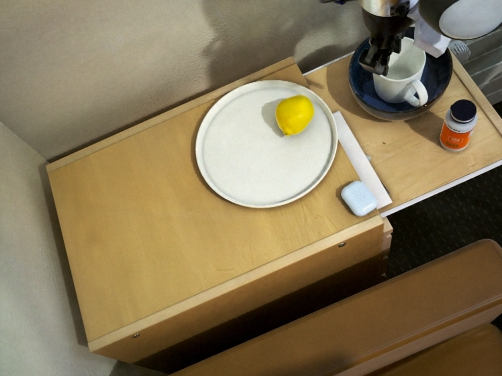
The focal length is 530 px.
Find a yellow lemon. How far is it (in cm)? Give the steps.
Position in the image: (301, 106)
Endpoints: (277, 121), (314, 108)
Apparent size = √((314 − 277)² + (121 − 108)²) = 39 px
Real size ≈ 7.0 cm
Distance from the camera = focal length × real size / apparent size = 530 × 7.0 / 39 = 95.1 cm
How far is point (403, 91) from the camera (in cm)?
95.6
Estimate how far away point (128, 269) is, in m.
0.949
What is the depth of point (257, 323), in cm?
116.4
